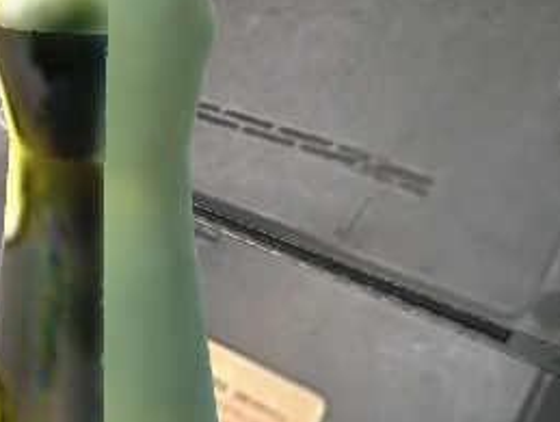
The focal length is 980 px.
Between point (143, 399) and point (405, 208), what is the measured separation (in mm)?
134

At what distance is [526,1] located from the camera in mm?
213

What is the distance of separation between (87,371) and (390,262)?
133 millimetres

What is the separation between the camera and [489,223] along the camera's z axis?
20.2 cm

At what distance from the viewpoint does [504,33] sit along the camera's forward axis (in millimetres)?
213

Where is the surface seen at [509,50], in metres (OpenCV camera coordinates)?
(0.046, -0.033, 0.211)

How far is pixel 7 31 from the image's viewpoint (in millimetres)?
74

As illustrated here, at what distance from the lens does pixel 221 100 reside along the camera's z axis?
0.775ft

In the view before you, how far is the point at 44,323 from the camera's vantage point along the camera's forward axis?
0.079m

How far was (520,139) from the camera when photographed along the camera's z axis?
0.671 ft

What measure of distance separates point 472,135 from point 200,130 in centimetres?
6.4

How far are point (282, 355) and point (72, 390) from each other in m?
0.132

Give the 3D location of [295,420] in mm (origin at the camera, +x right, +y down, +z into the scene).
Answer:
(3, 43, 204)

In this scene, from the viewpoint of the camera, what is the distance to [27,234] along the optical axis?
79mm

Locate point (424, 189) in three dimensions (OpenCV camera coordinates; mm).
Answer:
(29, -4, 209)

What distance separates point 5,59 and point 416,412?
0.139m

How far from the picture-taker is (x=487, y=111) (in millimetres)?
209
